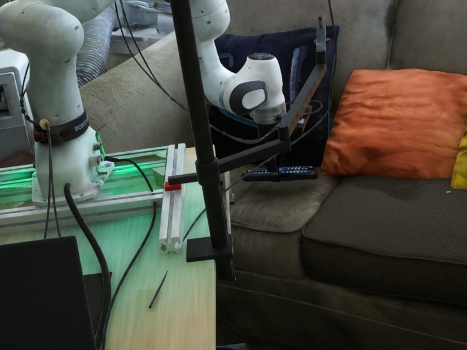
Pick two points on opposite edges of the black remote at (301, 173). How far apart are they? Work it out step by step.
Actual size ≈ 10.2 cm
Opposite edges: (280, 174), (318, 173)
Size in pixels = √((318 - 280)² + (174 - 173)²) = 38 px
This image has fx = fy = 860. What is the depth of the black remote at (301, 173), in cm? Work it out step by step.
Distance = focal length · actual size / size in pixels = 860 · 10.2 / 38 = 230.8 cm
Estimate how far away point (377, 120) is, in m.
2.33
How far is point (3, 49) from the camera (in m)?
3.46
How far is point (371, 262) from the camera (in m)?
2.05
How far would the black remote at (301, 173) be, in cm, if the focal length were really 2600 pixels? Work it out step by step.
Distance = focal length · actual size / size in pixels = 2600 · 10.2 / 38 = 697.9 cm
